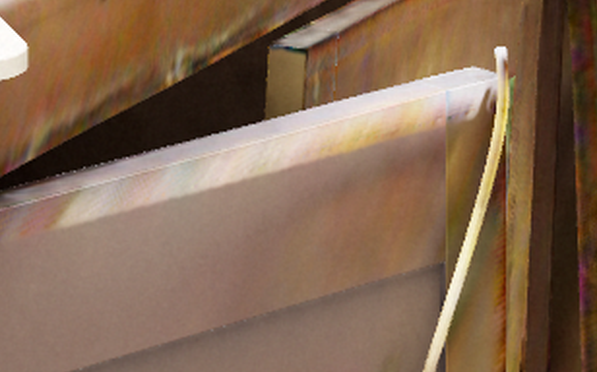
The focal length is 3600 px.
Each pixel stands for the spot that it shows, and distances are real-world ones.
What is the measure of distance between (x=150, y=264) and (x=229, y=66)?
2.599ft

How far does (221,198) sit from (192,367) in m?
0.094

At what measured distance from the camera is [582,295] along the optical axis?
2.631 meters

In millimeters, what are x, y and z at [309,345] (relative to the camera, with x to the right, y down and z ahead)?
(6, 88, 1977)

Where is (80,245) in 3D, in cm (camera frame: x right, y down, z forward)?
(-11.1, 3.0, 184.0)

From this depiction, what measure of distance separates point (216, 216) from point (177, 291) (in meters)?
0.045

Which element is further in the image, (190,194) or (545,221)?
(545,221)

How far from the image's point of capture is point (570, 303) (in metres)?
3.118

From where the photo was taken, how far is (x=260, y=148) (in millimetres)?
1909

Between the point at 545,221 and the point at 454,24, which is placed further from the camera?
the point at 545,221

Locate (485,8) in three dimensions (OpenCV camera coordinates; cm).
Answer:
(12.5, -11.8, 239.7)

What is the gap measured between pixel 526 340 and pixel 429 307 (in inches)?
23.09

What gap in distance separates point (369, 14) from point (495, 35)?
9.74 inches

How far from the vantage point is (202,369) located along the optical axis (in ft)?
6.319

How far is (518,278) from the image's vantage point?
2.567m

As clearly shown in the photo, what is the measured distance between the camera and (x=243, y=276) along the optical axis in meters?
1.923

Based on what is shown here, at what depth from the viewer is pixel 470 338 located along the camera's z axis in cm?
205.7

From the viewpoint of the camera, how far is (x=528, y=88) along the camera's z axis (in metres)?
2.521

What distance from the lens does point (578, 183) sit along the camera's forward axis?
2609mm

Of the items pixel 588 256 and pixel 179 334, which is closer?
pixel 179 334

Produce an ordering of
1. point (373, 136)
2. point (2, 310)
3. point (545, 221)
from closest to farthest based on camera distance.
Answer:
point (2, 310)
point (373, 136)
point (545, 221)

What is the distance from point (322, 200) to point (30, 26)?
0.660 ft

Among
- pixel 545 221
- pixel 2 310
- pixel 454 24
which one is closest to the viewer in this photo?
pixel 2 310
